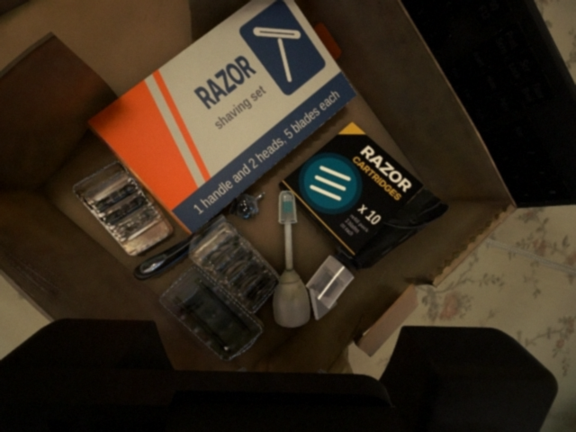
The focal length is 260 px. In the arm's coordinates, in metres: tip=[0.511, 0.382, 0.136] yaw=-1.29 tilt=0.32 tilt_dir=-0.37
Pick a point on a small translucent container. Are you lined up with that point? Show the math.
Small translucent container: at (330, 283)
Spot straight below the gripper: (262, 298)
Error right in the picture ≈ 0.060 m
Error up in the picture ≈ 0.022 m
Picture right, in the arm's axes = (cos(yaw), sin(yaw)) = (cos(-1.29), sin(-1.29)) = (0.277, -0.961)
Picture up, in the arm's axes = (-sin(yaw), cos(yaw)) = (0.961, 0.277)
Move = error right * picture right + error up * picture up = 0.060 * (0.277, -0.961) + 0.022 * (0.961, 0.277) = (0.038, -0.052) m
New position = tip + move = (0.511, 0.382) + (0.038, -0.052) = (0.549, 0.330) m
Length of the move = sqrt(0.038^2 + (-0.052)^2) = 0.064 m
Lined up (within 0.02 m)? 0.064 >= 0.02, so no
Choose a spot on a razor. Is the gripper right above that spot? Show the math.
Razor: at (151, 271)
Spot straight below the gripper: (262, 298)
Error right in the picture ≈ -0.094 m
Error up in the picture ≈ 0.035 m
Picture right, in the arm's axes = (cos(yaw), sin(yaw)) = (cos(-1.29), sin(-1.29)) = (0.277, -0.961)
Picture up, in the arm's axes = (-sin(yaw), cos(yaw)) = (0.961, 0.277)
Move = error right * picture right + error up * picture up = -0.094 * (0.277, -0.961) + 0.035 * (0.961, 0.277) = (0.008, 0.100) m
New position = tip + move = (0.511, 0.382) + (0.008, 0.100) = (0.519, 0.482) m
Length of the move = sqrt(0.008^2 + 0.100^2) = 0.100 m
Lined up (within 0.02 m)? 0.100 >= 0.02, so no
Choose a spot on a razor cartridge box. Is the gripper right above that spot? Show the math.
Razor cartridge box: at (375, 221)
Spot straight below the gripper: (262, 298)
Error right in the picture ≈ 0.097 m
Error up in the picture ≈ 0.079 m
Picture right, in the arm's axes = (cos(yaw), sin(yaw)) = (cos(-1.29), sin(-1.29)) = (0.277, -0.961)
Picture up, in the arm's axes = (-sin(yaw), cos(yaw)) = (0.961, 0.277)
Move = error right * picture right + error up * picture up = 0.097 * (0.277, -0.961) + 0.079 * (0.961, 0.277) = (0.103, -0.071) m
New position = tip + move = (0.511, 0.382) + (0.103, -0.071) = (0.614, 0.311) m
Length of the move = sqrt(0.103^2 + (-0.071)^2) = 0.125 m
Lined up (within 0.02 m)? 0.125 >= 0.02, so no
